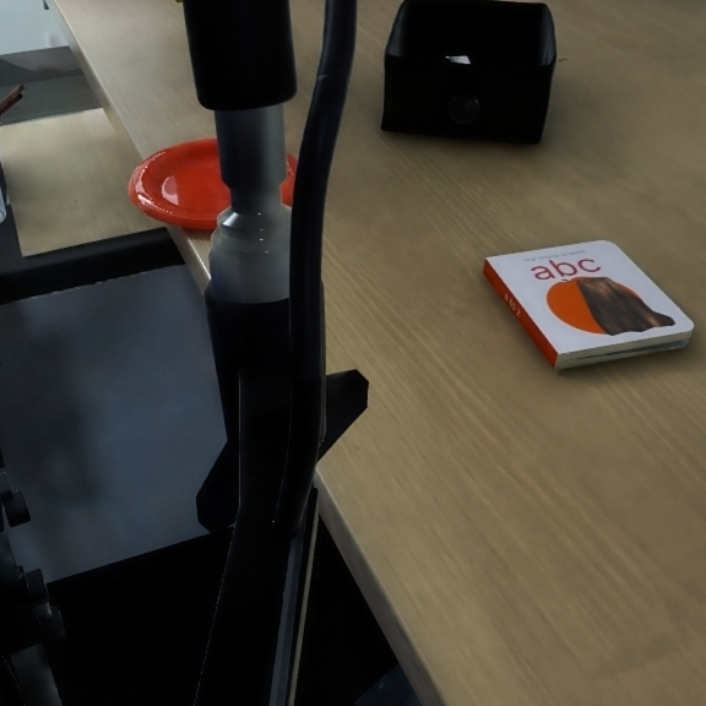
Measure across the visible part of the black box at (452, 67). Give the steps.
True span: about 13.5 cm
Opposite edges: (383, 63), (553, 74)
Apparent span = sqrt((553 - 383)^2 + (74 - 63)^2) = 170 px
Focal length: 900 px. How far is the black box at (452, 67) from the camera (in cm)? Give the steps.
Distance = focal length * true span / apparent span = 900 * 13.5 / 170 = 71.5 cm
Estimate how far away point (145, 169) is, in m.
0.70
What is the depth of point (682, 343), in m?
0.53
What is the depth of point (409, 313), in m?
0.56
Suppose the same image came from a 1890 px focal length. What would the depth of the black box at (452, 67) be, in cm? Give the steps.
Distance = focal length * true span / apparent span = 1890 * 13.5 / 170 = 150.1 cm
